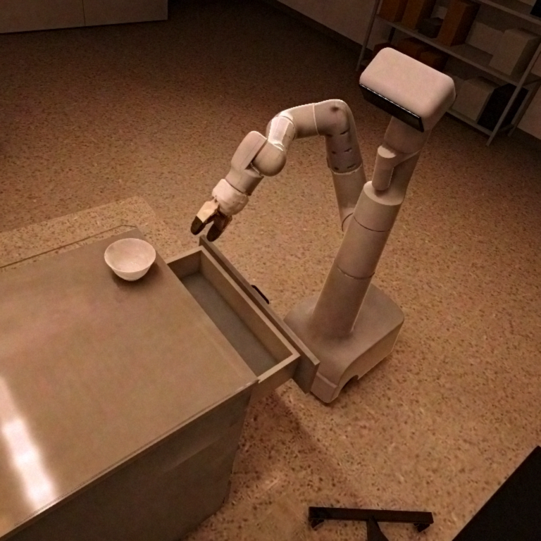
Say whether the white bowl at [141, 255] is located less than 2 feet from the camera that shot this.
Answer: No.
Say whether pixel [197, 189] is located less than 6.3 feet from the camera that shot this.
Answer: No.
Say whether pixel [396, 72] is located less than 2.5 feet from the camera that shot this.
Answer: No.
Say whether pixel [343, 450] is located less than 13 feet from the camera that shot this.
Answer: Yes.
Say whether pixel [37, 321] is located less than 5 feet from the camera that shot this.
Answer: Yes.
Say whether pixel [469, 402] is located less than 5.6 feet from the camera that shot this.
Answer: No.
